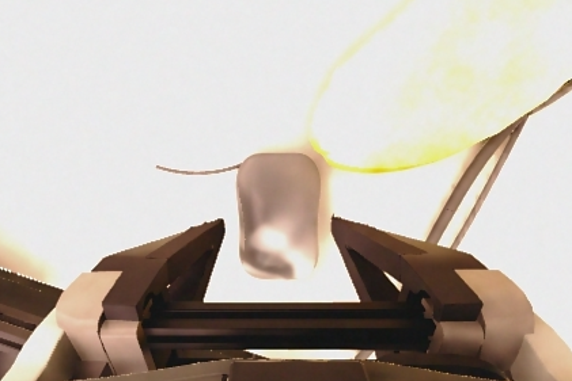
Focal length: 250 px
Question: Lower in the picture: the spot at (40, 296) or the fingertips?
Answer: the spot at (40, 296)

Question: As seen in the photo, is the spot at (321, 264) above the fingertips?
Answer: no

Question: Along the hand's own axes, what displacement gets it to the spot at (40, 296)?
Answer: left: 21.4 cm, down: 10.0 cm and forward: 2.7 cm

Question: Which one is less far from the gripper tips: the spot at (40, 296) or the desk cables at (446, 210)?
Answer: desk cables at (446, 210)

